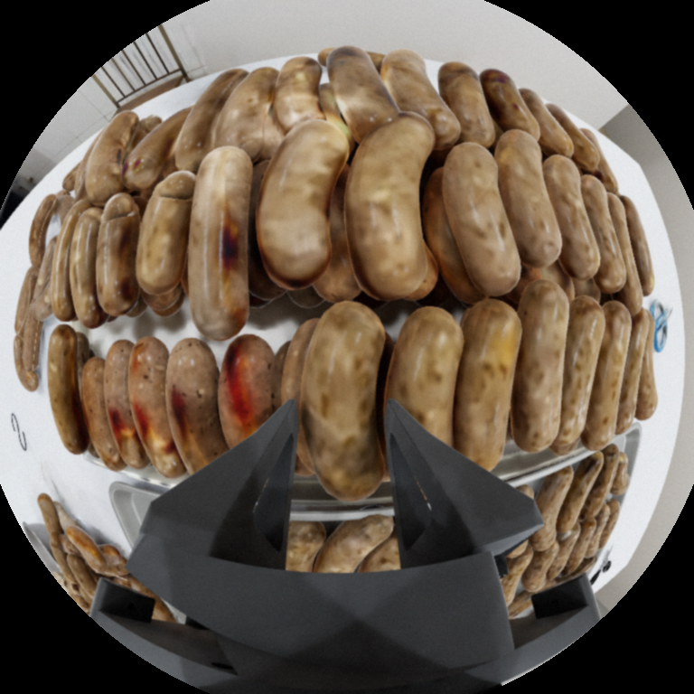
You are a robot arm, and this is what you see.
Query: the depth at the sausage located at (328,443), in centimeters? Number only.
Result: 10.1
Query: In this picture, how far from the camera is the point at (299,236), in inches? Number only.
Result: 4.0
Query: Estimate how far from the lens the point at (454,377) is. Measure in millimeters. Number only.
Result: 109
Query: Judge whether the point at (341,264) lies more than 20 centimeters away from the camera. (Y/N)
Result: N
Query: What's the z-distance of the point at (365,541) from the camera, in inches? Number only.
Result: 5.8
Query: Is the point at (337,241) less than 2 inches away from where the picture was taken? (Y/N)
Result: N
